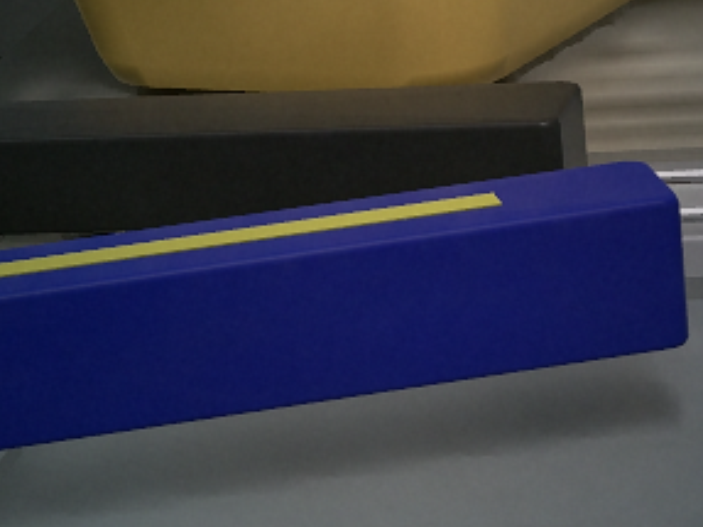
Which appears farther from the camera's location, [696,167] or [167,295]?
[696,167]

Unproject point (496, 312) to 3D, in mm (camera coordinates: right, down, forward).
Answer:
(28, 9, 604)

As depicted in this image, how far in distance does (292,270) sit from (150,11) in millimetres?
249

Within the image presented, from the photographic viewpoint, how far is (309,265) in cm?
59.6

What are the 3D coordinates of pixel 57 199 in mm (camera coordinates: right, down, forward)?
(-68, -15, 727)

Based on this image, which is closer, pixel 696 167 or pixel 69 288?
pixel 69 288

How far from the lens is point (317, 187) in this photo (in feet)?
2.331

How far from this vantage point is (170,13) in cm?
82.9

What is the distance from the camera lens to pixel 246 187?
715mm

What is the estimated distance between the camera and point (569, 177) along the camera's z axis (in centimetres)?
62.3

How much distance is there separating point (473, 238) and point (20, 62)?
1.076ft

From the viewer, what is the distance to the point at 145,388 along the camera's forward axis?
0.598 meters

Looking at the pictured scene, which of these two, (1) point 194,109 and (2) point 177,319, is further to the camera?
(1) point 194,109

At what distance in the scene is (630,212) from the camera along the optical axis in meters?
0.602

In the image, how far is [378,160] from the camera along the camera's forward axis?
70.5 centimetres

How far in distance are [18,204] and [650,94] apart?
0.560 feet

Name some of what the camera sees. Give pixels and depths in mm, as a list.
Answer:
- blue box (40, 368): 593 mm

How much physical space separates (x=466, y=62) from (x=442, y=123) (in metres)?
0.107
